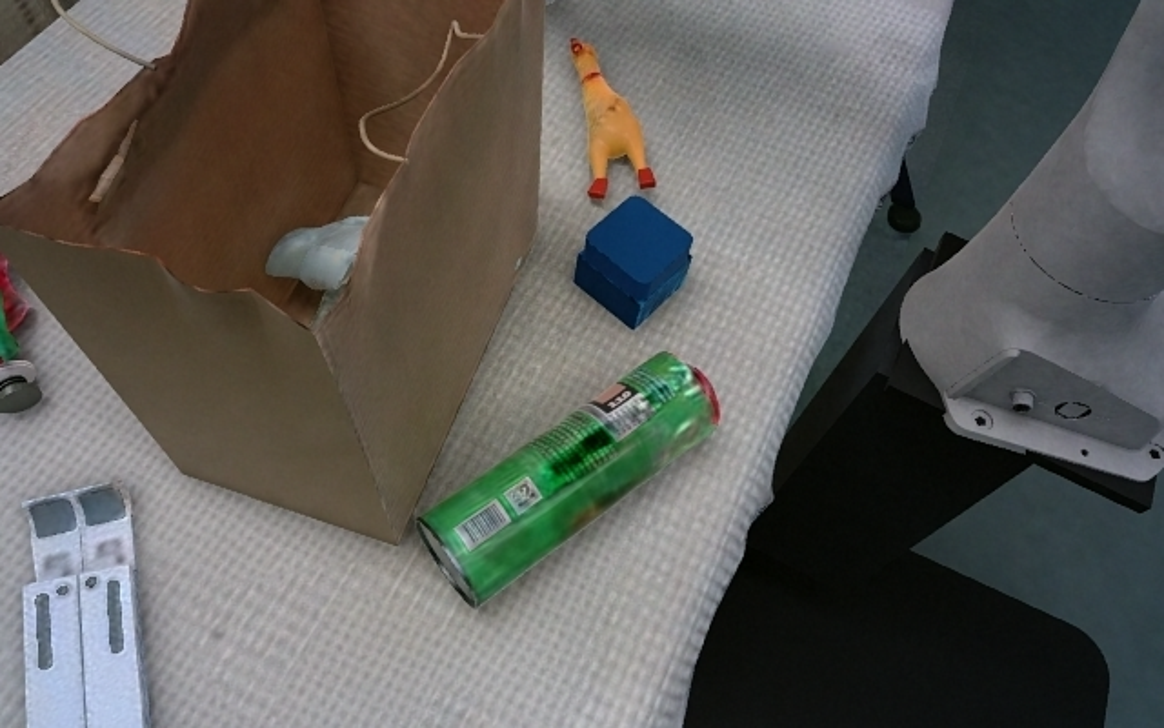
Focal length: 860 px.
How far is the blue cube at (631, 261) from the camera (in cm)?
66.0
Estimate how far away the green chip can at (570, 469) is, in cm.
55.5
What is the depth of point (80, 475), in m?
0.57
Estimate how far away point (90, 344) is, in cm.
42.1
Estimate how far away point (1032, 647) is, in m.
1.16
